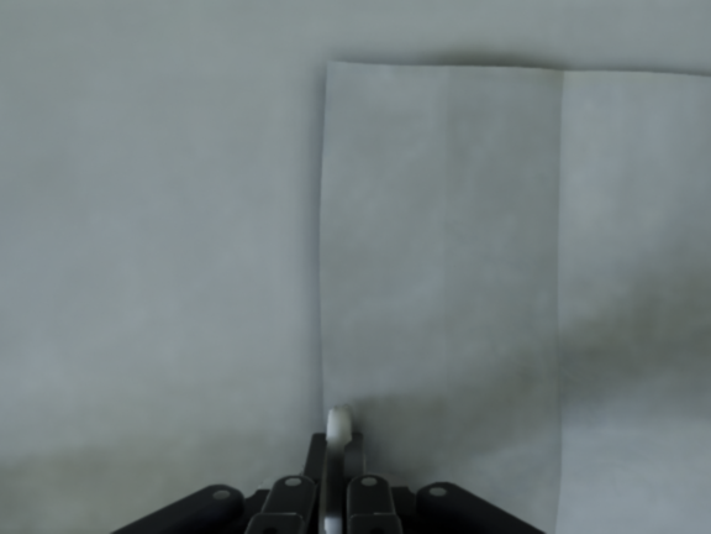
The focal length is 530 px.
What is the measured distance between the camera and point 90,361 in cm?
21.5

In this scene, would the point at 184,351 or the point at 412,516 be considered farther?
the point at 184,351

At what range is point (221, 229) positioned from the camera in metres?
0.209

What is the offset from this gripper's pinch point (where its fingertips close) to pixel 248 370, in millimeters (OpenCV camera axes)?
(-37, -29, 21)

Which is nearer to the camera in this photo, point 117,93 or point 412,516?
point 412,516

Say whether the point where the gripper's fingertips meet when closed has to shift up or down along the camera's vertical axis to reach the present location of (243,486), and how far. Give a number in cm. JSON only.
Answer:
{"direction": "down", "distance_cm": 1.9}

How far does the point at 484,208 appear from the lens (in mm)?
196

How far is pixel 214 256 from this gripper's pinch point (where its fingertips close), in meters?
0.090

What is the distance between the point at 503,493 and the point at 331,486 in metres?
0.068

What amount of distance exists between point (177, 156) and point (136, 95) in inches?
1.07

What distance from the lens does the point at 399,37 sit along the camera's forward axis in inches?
7.90

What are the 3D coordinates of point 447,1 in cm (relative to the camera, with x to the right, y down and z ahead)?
(3.4, -9.9, 19.9)

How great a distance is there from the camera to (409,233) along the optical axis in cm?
19.2

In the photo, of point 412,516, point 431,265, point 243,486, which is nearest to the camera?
point 412,516

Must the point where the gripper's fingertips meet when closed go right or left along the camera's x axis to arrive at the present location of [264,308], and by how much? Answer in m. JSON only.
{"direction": "left", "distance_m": 0.030}

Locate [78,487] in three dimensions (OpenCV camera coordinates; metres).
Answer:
(-0.113, 0.090, 0.220)

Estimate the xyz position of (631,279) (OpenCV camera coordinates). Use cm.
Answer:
(10.7, 0.5, 20.4)

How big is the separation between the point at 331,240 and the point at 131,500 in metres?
0.137

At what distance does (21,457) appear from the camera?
0.719ft

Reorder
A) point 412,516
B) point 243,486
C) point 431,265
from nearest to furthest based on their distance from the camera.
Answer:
point 412,516 < point 431,265 < point 243,486

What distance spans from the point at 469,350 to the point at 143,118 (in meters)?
0.152

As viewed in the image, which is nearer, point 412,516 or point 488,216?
point 412,516

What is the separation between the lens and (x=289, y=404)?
21.5 cm

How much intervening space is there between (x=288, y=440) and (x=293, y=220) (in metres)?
0.088

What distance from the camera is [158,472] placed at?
0.218m

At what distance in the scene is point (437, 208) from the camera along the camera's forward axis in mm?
193

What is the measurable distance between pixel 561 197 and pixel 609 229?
22 millimetres
